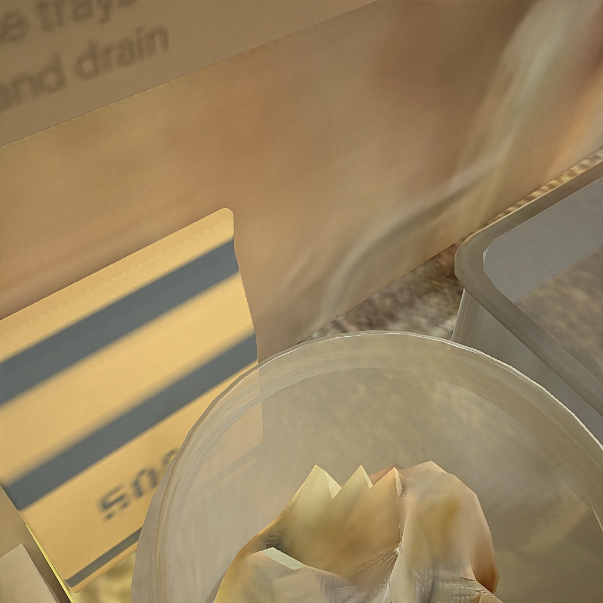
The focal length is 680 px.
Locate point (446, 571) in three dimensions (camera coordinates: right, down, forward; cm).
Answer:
(3.0, 5.6, 14.2)

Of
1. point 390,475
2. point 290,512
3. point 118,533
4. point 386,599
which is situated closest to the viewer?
point 386,599

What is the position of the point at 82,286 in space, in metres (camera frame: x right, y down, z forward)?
(-0.051, -0.004, 0.160)

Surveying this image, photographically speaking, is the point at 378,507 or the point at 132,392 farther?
the point at 132,392

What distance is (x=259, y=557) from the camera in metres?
0.14

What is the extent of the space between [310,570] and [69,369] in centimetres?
7.9

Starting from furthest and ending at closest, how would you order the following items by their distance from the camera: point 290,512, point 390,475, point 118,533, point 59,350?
point 118,533, point 290,512, point 59,350, point 390,475

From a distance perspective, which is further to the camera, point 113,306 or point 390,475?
point 113,306

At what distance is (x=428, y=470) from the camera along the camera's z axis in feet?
0.51

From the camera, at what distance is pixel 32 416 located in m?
0.17

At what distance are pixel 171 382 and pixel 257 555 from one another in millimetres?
63

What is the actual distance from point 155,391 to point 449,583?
0.304 ft

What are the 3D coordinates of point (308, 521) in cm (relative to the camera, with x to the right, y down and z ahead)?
(0.2, 6.0, 18.6)

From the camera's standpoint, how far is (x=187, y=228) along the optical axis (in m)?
0.17

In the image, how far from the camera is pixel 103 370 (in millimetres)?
176

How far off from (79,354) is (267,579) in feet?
0.23

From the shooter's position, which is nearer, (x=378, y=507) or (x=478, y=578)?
(x=378, y=507)

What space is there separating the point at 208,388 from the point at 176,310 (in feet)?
0.11

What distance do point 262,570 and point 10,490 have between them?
0.07 meters

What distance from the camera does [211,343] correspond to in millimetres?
196

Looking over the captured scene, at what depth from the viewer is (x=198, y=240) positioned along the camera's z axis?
175mm

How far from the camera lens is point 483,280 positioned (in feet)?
0.83

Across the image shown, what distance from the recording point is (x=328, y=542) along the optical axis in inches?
6.94
